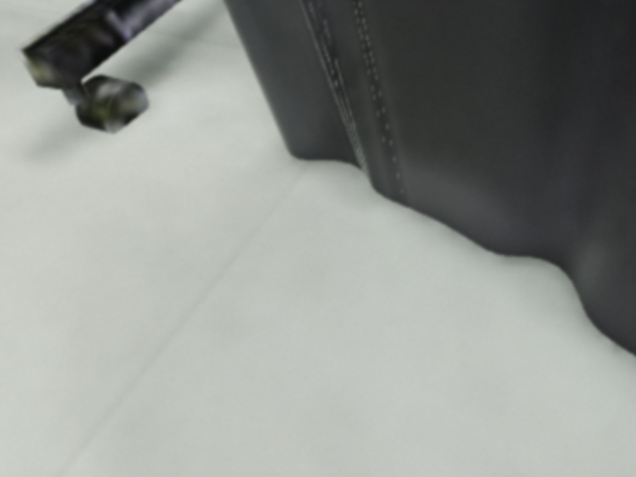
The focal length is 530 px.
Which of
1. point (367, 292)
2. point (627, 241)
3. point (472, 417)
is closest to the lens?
point (627, 241)

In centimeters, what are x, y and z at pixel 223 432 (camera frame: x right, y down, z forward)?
(-4.2, 8.7, 24.7)

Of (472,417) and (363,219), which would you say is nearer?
(472,417)

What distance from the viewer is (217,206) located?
1.144 ft

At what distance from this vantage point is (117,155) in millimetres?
400

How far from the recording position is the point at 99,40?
40.3 centimetres

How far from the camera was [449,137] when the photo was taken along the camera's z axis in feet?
0.807

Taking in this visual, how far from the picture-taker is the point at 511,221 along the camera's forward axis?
0.859 ft

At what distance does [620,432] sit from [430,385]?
0.082 m

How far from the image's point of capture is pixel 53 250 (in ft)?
1.119

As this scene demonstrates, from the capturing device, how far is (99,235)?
1.130ft

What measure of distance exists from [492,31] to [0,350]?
0.942ft

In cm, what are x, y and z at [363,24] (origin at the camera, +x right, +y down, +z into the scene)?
(2.1, -9.9, 23.9)

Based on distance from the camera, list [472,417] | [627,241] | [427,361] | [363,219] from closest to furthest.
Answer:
[627,241], [472,417], [427,361], [363,219]

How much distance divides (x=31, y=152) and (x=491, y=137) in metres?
0.349

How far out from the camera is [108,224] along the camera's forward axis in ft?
1.149

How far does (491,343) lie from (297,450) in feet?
0.342

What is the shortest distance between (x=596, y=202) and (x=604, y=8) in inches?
3.43

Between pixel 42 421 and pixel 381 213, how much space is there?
0.206 m

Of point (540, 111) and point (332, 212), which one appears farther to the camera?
point (332, 212)

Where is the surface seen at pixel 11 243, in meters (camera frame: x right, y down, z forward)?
(-0.192, 0.002, 0.350)

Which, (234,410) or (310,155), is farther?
(310,155)

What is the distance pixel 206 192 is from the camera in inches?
14.16
